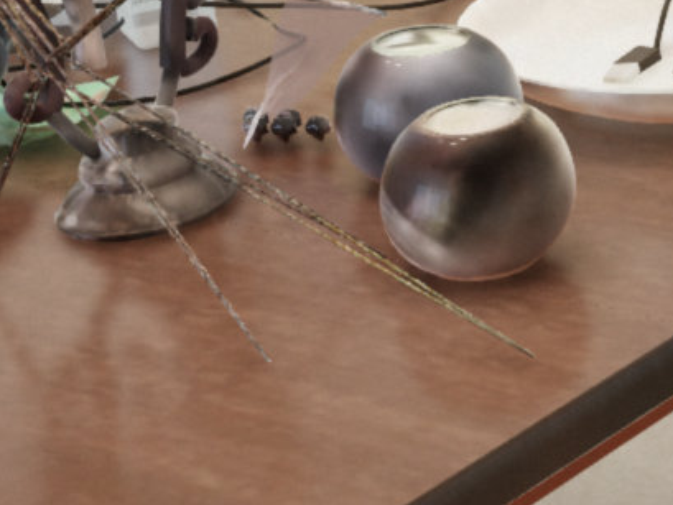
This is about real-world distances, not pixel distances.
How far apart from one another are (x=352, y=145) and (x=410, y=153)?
0.101 meters

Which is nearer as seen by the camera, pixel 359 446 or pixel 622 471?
pixel 359 446

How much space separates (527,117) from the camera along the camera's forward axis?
1072 millimetres

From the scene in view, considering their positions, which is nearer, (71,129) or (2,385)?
(2,385)

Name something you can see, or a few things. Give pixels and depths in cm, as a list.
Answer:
- black cable (629, 69): 125.3 cm
- round candle holder (501, 173): 105.5 cm
- wire ornament (51, 56): 104.4 cm

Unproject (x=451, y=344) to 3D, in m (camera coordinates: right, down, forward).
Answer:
(0.042, 0.034, 1.032)

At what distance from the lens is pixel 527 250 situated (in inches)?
42.08

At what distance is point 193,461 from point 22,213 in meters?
0.277

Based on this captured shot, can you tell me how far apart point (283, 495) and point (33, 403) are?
0.134m

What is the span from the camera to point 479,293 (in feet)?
3.519

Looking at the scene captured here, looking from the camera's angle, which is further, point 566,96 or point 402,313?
point 566,96

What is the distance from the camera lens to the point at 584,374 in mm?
994

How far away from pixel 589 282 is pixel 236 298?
0.452 ft

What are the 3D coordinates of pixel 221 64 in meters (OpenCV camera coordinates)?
(-0.056, -0.091, 1.373)

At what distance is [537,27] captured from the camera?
1.312 meters

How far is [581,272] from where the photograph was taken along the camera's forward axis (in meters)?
1.079

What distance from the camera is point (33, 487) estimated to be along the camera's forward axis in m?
0.965

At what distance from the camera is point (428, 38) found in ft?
3.875
